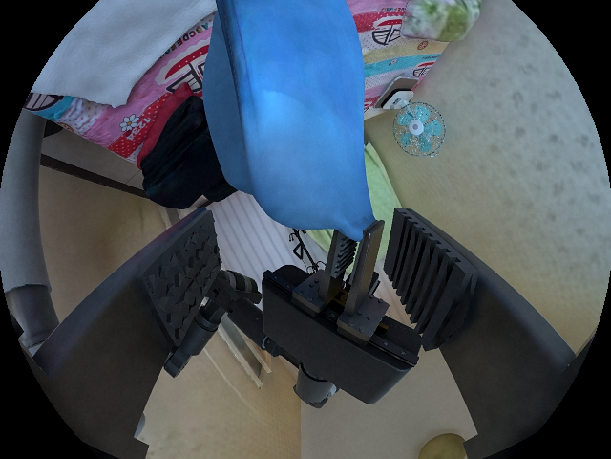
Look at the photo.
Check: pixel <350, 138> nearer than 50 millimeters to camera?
No
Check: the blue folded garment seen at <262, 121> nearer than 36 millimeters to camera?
No
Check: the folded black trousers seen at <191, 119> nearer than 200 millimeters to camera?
No
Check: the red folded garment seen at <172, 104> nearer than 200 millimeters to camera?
No
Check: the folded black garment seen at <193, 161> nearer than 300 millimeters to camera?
No
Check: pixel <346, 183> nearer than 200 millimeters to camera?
Yes
